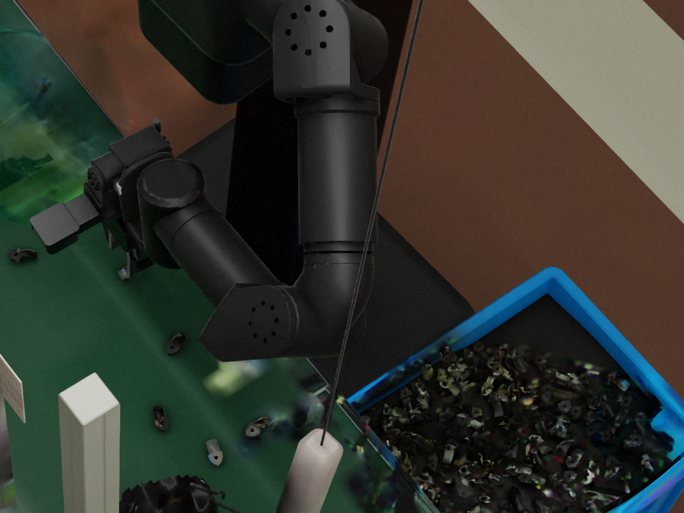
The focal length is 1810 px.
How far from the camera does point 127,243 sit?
2.216 metres

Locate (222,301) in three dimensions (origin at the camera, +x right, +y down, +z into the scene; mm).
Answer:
(-129, 49, 1947)

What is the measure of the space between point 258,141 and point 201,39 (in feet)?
1.863

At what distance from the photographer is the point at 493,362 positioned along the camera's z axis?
2552mm

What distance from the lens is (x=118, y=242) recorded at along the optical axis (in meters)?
2.246

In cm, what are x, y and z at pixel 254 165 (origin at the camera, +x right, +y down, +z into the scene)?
(-12.9, -13.4, 266.7)

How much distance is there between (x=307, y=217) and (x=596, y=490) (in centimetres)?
78.2

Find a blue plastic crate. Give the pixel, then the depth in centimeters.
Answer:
(649, 384), 256.8 centimeters

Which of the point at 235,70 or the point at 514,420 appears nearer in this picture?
the point at 235,70

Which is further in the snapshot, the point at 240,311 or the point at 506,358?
the point at 506,358

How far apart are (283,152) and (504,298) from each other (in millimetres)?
382

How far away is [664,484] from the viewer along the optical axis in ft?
8.115

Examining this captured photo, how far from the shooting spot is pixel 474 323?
2.583m

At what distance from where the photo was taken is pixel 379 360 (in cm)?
293.4

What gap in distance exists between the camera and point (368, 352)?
2.940 m

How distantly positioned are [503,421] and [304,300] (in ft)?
2.231

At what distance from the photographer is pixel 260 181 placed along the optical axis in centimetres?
268.3

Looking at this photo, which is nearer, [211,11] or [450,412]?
[211,11]
